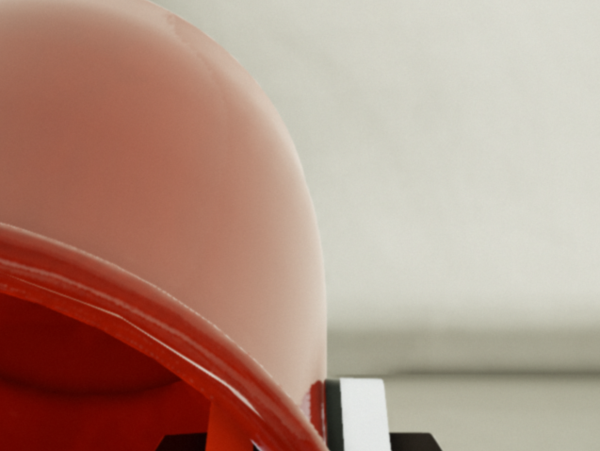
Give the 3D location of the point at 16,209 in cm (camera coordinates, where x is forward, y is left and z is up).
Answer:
(9.6, 2.5, 0.1)

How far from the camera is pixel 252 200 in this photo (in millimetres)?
128

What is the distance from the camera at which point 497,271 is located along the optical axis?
10.93 inches

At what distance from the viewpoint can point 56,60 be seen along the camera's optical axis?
4.91 inches

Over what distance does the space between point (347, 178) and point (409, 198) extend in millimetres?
16

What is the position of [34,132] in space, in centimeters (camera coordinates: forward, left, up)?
(11.0, 2.7, 0.9)

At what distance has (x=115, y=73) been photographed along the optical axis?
0.417 feet

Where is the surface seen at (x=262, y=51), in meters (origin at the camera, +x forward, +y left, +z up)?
(0.248, 0.009, 0.040)

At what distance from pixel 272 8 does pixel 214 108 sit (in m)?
0.113

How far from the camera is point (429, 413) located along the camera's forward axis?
0.925 feet

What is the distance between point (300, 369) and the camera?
4.55 inches

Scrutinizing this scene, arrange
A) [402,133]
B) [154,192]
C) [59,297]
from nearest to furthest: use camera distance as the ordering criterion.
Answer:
[59,297] → [154,192] → [402,133]

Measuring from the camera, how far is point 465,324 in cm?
28.6

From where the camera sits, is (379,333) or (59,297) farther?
(379,333)

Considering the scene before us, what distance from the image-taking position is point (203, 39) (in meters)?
0.155

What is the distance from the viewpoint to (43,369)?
0.189 meters

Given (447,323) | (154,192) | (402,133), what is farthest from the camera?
(447,323)

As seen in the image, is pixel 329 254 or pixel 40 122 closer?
pixel 40 122

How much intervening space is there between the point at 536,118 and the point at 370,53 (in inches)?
1.67

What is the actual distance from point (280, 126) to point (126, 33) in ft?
0.098

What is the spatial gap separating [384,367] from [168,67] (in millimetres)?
174
